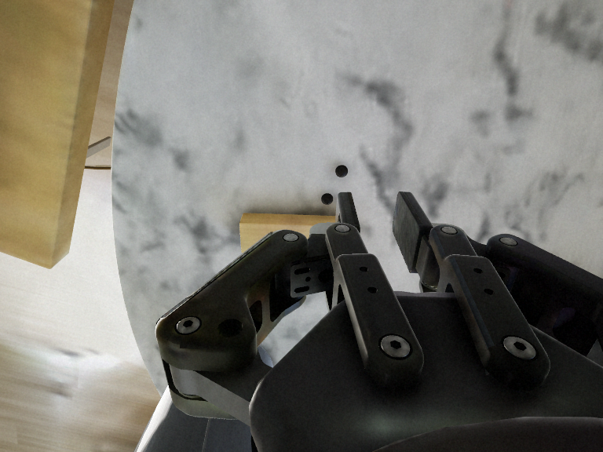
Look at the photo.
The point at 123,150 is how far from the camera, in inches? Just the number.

8.6

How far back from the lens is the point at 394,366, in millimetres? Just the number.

67

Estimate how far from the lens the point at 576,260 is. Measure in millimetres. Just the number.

248

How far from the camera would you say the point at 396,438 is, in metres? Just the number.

0.061

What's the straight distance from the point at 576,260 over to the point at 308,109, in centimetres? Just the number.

21.9

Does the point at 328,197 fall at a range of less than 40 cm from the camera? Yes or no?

yes

